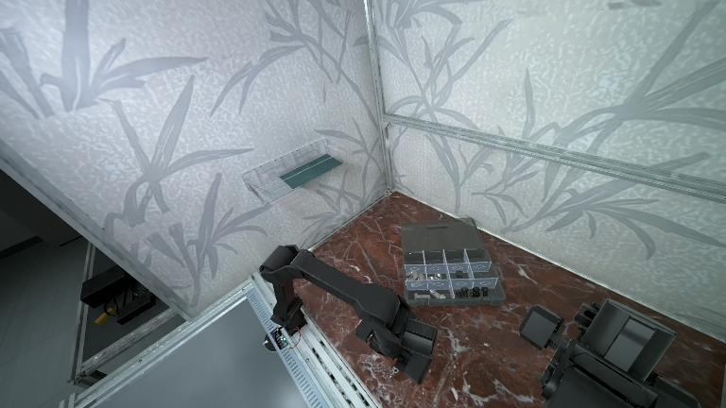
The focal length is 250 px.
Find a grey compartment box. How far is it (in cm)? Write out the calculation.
Position in the image: (433, 252)
Endpoints: (402, 264), (492, 261)
Size in the image = sqrt((492 - 402)**2 + (264 - 261)**2) = 90 px
Actual size ~ 30.3 cm
Depth = focal length * actual size / size in the image = 250 * 30.3 / 90 = 84.2 cm
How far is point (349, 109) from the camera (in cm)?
104.3
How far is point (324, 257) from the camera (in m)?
1.057
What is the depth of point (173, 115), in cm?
67.5
